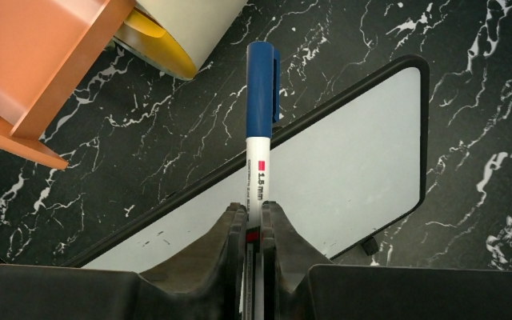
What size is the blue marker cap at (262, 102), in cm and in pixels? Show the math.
Physical size: about 4.0 cm
Opposite edges: (262, 136), (263, 41)
Size in the image = sqrt((263 - 262)^2 + (136 - 41)^2) = 95 px
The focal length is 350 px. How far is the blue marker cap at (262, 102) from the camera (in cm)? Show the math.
Depth = focal length * physical size / size in the image = 350 * 4.0 / 95 = 14.7 cm
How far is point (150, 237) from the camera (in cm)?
22.2
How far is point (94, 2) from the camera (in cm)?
22.7
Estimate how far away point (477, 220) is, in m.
0.39
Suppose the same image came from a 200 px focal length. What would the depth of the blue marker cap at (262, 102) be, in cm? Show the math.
Depth = focal length * physical size / size in the image = 200 * 4.0 / 95 = 8.4 cm
